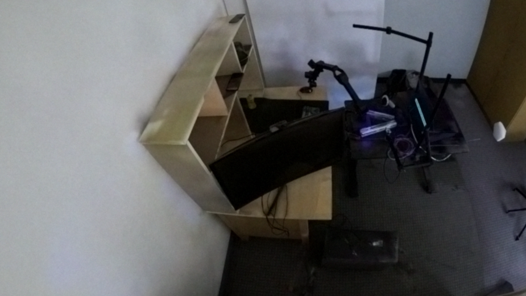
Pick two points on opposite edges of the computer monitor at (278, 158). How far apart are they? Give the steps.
Physical span ≈ 73.3 cm
Edge pixels: (223, 191), (345, 120)
Apparent span = √((345 − 223)² + (191 − 120)²) = 141 px
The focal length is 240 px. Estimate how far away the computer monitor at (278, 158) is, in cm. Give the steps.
Depth = focal length × physical span / apparent span = 240 × 73.3 / 141 = 124.8 cm
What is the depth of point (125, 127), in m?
0.92
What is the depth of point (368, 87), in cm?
241.8
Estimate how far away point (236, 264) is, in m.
1.93
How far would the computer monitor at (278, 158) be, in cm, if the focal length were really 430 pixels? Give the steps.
Depth = focal length × physical span / apparent span = 430 × 73.3 / 141 = 223.5 cm
